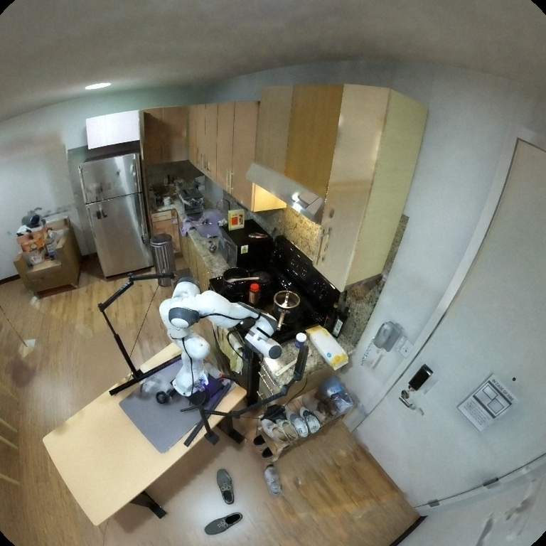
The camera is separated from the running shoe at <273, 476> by 1.52 metres.
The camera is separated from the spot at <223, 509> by 1.31 metres.
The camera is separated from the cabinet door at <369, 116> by 0.80 metres.
